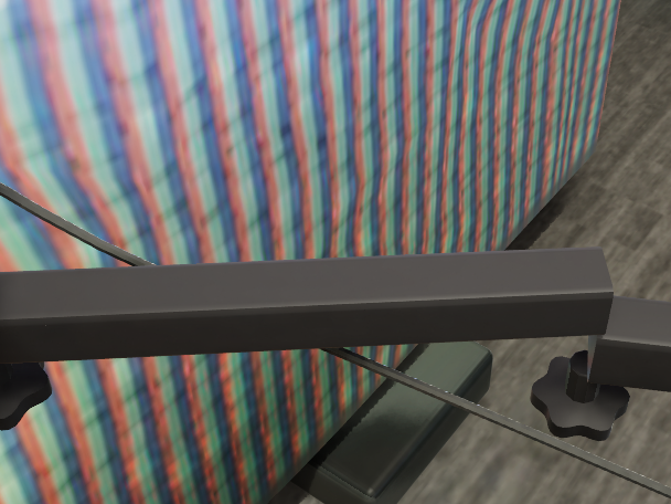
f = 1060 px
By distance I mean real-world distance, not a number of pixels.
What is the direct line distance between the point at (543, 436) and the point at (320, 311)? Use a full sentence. Measured point to point, the point at (543, 436) and the point at (320, 311) are 4.2 inches apart.
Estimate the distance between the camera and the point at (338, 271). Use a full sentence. Relative to the camera, the point at (338, 271) sits at a depth of 14.9 inches.
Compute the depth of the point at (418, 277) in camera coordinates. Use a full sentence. The point at (418, 277) has a depth from the camera of 14.8 inches.
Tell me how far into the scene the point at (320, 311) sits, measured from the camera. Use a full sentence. Looking through the camera, the point at (320, 311) is about 14.6 inches away.
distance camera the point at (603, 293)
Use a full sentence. Along the camera's viewing axis, the point at (603, 293) is 14.5 inches out.
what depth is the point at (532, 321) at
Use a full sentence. Looking through the camera, the point at (532, 321) is about 14.9 inches away.
